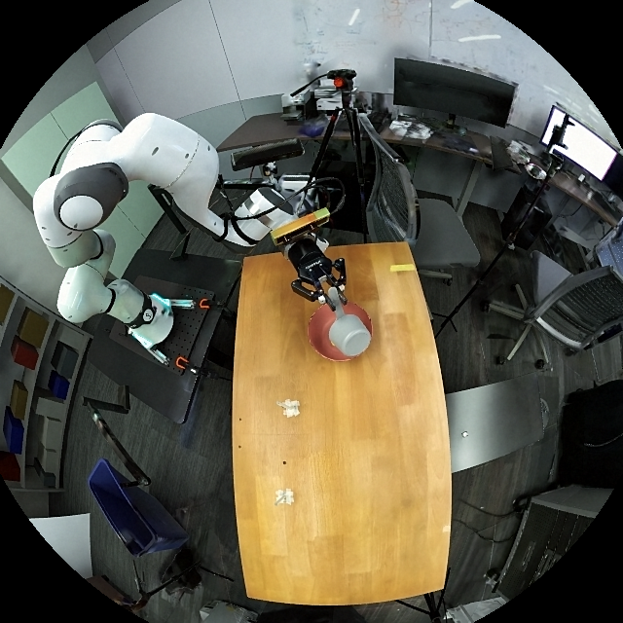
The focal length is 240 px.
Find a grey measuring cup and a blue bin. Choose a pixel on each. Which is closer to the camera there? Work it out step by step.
Grey measuring cup: pixel (351, 341), depth ~ 50.6 cm
Blue bin: pixel (132, 505), depth ~ 60.5 cm
Depths: 50.6 < 60.5
Answer: grey measuring cup
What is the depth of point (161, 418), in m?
1.356
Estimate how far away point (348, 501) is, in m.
0.483
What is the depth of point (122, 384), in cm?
68.1
